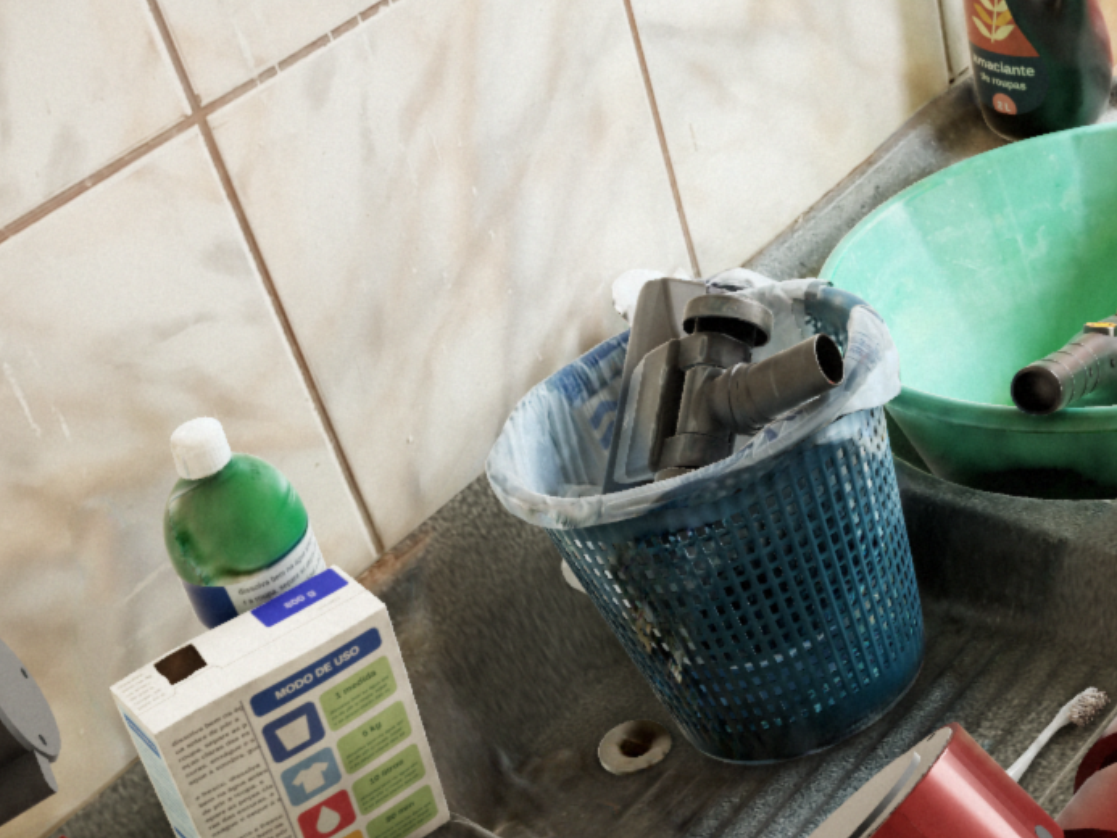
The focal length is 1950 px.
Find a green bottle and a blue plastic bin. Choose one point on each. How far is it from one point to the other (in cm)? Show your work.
Green bottle: pixel (231, 542), depth ≈ 107.7 cm
Blue plastic bin: pixel (763, 659), depth ≈ 125.5 cm
Offset in the image plane ≈ 30.0 cm
Depth offset = 125.5 − 107.7 = 17.8 cm
Total distance = √(offset in the image plane² + depth offset²) = √(30.0² + 17.8²) = 34.9 cm
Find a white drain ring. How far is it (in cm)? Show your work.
Position in the image: (643, 751)
Edges: (601, 763), (667, 730)
Span in the image = √((667 − 601)² + (763 − 730)²) = 74 px
Physical span ≈ 5.1 cm
Depth = focal length × physical span ÷ span in the image = 1950 × 5.1 ÷ 74 = 134.4 cm
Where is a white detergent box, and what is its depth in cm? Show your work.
Position in the image: (263, 719)
Edges: (169, 820), (412, 692)
Span in the image = √((412 − 169)² + (820 − 692)²) = 275 px
Physical span ≈ 15.1 cm
Depth = focal length × physical span ÷ span in the image = 1950 × 15.1 ÷ 275 = 107.1 cm
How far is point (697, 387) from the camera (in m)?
1.21
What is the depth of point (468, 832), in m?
1.19
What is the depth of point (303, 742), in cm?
108.7
